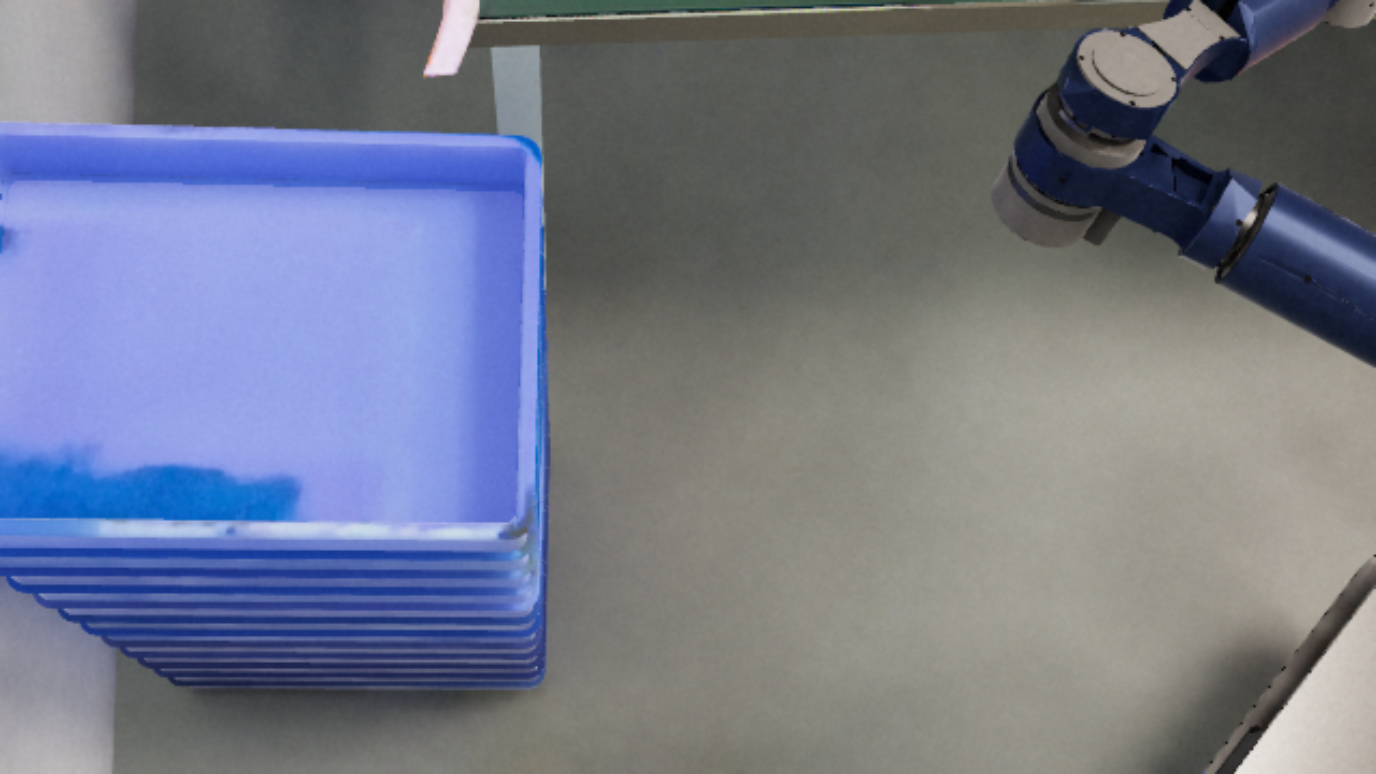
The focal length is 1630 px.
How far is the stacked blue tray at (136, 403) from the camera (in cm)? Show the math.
Actual size ≈ 28.5 cm
Edge pixels: (267, 550), (271, 129)
Apparent size = √((271 - 267)² + (550 - 129)²) = 421 px
Distance from the camera = focal length · actual size / apparent size = 1630 · 28.5 / 421 = 110.3 cm
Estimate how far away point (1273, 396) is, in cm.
189.9
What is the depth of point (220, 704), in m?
1.707
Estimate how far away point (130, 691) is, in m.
1.704
